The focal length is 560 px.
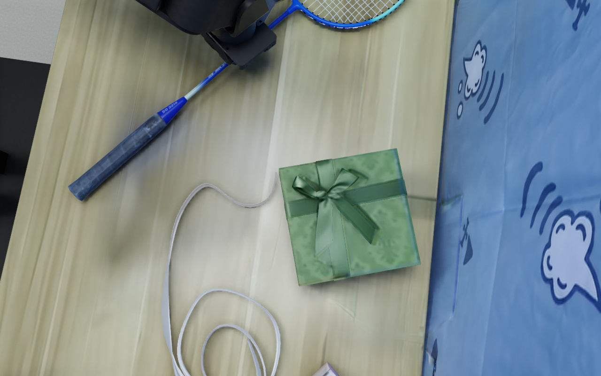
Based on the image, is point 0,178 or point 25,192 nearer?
point 25,192

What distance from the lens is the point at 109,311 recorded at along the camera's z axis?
2.553 feet

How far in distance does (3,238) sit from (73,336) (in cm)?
63.6

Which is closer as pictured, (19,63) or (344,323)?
(344,323)

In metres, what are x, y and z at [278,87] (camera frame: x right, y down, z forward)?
(-0.033, -0.150, 0.835)

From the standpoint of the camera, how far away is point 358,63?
84.4 cm

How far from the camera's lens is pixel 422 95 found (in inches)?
33.00

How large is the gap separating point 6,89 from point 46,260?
28.83 inches

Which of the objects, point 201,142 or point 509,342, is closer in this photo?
point 509,342

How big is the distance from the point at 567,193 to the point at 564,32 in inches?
5.91

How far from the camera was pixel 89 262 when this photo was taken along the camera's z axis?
0.788 m

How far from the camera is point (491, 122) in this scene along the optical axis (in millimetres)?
639

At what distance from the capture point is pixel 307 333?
2.561 feet

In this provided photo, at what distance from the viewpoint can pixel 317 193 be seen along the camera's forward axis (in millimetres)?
704

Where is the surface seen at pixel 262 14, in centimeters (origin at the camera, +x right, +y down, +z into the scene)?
(-4.5, -20.8, 67.4)

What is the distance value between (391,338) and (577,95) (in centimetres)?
44.9

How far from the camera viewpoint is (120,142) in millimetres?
785
